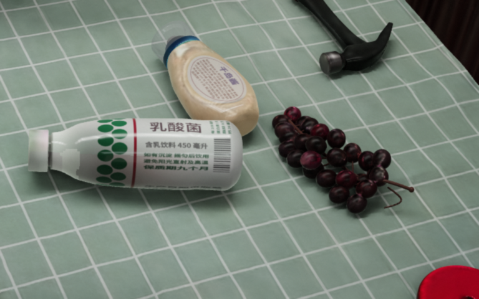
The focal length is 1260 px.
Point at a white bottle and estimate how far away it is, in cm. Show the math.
Location: (191, 147)
Edges: (144, 188), (145, 118)
Apparent span = sqrt((145 - 144)**2 + (188 - 118)**2) = 70 px
Real span ~ 6.7 cm
Depth = focal length * real span / apparent span = 1260 * 6.7 / 70 = 120.6 cm
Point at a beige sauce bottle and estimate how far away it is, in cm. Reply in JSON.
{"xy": [204, 81], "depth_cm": 130.1}
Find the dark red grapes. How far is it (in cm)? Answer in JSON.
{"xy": [302, 137], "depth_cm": 128.1}
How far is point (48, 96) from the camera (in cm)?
131.2
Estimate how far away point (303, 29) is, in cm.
146.4
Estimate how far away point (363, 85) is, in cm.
140.4
